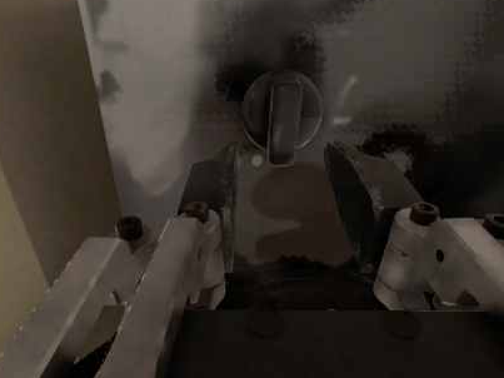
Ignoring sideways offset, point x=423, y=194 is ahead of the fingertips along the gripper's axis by 4 centimetres.
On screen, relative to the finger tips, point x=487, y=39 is higher.
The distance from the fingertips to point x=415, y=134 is 8 centimetres.
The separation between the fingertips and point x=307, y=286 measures 12 centimetres.
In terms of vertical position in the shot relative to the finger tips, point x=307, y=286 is further down.
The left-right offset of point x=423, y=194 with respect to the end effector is 9 centimetres to the right.
